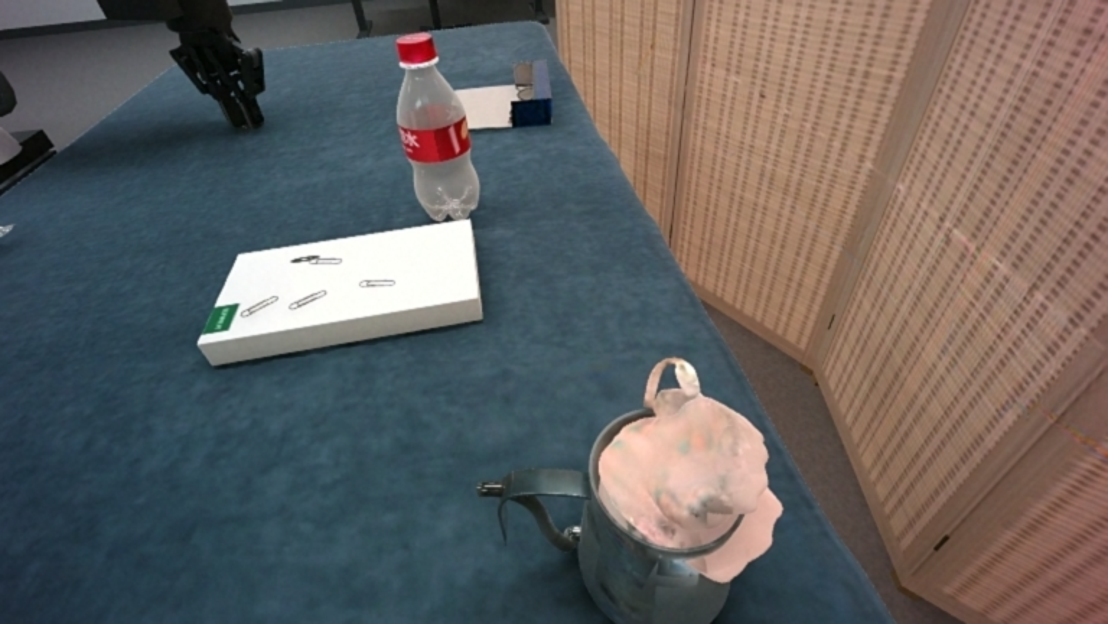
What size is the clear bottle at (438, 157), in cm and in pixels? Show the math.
True size ~ 12.8 cm
Endpoints: (420, 63), (450, 216)
Apparent size = sqrt((450 - 420)**2 + (216 - 63)**2) = 156 px
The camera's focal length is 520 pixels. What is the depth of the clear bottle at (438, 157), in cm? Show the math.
Depth = focal length * true size / apparent size = 520 * 12.8 / 156 = 42.7 cm
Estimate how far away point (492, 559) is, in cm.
25.9
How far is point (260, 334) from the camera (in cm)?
36.4
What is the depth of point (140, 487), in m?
0.303
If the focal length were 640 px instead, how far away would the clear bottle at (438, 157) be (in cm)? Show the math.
Depth = focal length * true size / apparent size = 640 * 12.8 / 156 = 52.5 cm
